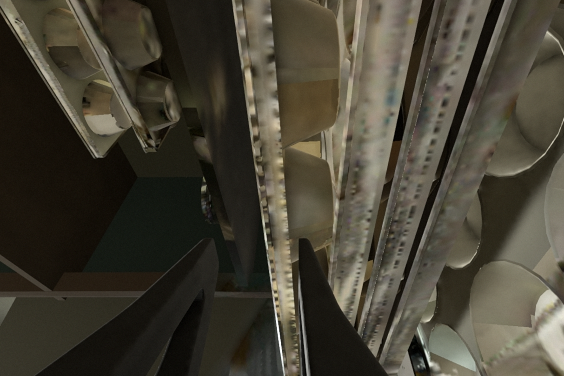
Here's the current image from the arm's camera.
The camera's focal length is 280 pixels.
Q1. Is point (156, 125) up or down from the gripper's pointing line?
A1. down

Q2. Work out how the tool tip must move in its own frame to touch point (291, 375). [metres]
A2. 0.009 right, 0.161 down, 0.026 forward

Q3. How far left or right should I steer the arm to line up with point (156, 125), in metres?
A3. 0.158 left

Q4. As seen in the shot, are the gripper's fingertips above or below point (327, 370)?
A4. above

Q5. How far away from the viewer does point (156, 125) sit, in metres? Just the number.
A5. 0.339

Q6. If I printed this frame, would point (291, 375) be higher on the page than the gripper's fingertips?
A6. no

